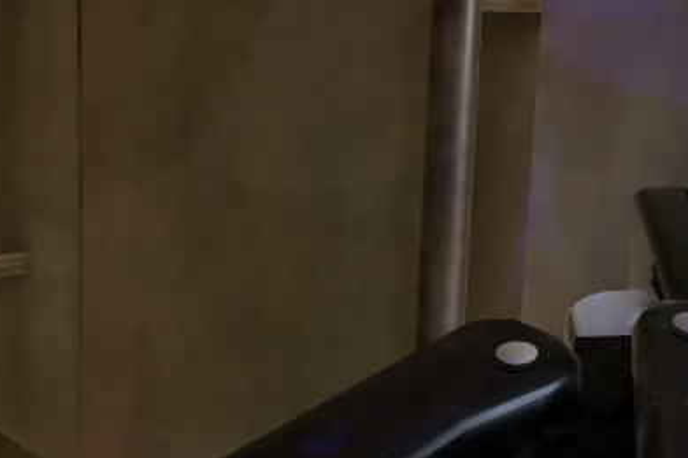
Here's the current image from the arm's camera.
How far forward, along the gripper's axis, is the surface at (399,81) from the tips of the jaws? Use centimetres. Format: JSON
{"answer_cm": 18.2}
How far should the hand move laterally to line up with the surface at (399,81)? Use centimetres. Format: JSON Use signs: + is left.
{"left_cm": 4.5}
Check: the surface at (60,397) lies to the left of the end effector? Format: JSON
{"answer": true}
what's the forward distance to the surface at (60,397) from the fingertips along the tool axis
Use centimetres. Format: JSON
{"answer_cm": 29.2}
